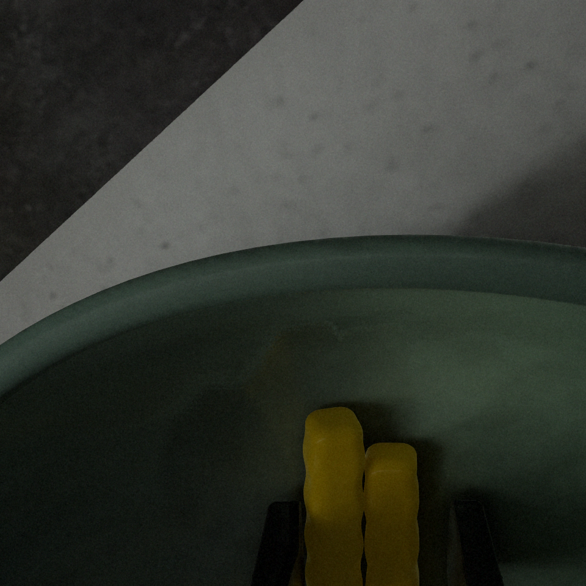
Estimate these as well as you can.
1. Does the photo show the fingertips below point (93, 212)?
yep
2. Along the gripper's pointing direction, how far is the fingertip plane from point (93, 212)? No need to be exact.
4 cm
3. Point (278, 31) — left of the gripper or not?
yep
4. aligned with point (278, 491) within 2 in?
yep
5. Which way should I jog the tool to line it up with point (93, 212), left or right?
left
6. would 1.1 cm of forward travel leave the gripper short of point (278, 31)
yep
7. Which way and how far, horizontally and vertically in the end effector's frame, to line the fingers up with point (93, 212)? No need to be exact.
left by 7 cm / up by 6 cm
